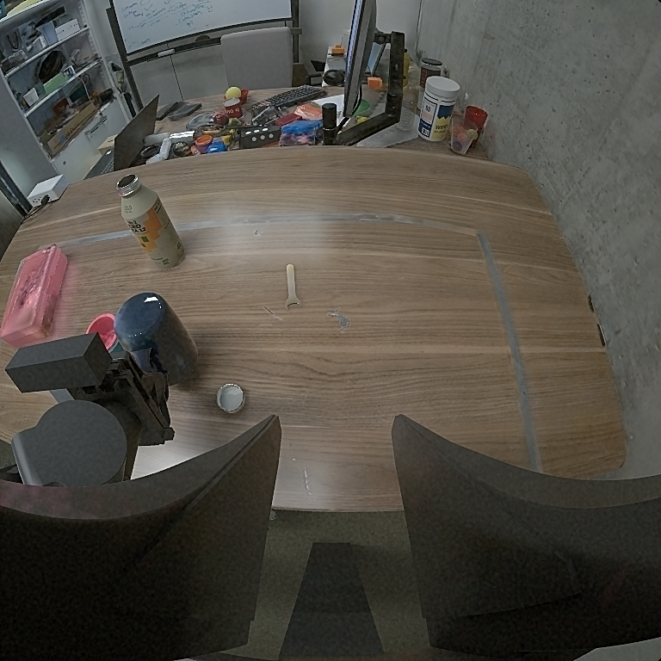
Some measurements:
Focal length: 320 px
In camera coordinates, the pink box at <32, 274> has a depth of 457 millimeters.
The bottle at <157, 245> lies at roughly 459 millimeters from the camera.
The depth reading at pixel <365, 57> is 604 millimeters.
